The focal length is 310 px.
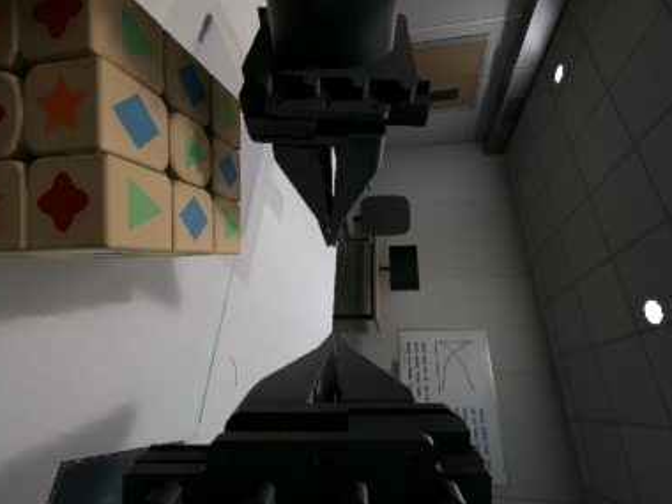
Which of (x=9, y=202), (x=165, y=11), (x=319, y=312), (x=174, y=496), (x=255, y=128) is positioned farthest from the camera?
(x=319, y=312)

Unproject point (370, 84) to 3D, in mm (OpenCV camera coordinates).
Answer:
(14, -70, 130)

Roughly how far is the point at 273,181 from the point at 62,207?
38.1 cm

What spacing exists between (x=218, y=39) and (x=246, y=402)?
377 millimetres

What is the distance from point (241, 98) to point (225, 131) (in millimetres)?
42

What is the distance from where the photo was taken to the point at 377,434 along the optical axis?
69mm

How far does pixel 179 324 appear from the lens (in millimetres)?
260

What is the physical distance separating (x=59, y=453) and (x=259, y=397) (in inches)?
6.32

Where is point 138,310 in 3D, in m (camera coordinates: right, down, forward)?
(-0.137, 0.041, 0.221)

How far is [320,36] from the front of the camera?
123 mm

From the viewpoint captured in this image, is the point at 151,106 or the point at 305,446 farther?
the point at 151,106

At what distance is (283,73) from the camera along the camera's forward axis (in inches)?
5.12

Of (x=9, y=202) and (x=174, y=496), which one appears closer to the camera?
(x=174, y=496)

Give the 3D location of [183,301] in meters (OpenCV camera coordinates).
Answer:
(-0.129, 0.042, 0.265)

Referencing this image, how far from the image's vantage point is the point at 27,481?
0.154m

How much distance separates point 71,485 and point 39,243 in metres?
0.156

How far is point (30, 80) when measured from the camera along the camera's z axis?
0.103 meters

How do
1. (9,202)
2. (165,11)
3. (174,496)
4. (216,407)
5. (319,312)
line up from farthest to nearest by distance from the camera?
(319,312)
(216,407)
(165,11)
(9,202)
(174,496)

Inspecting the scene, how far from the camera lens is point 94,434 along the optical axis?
18.7 centimetres

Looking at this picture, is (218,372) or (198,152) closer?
(198,152)

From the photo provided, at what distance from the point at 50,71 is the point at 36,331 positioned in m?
0.127

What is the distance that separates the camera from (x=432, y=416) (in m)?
0.078

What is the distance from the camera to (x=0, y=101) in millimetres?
105
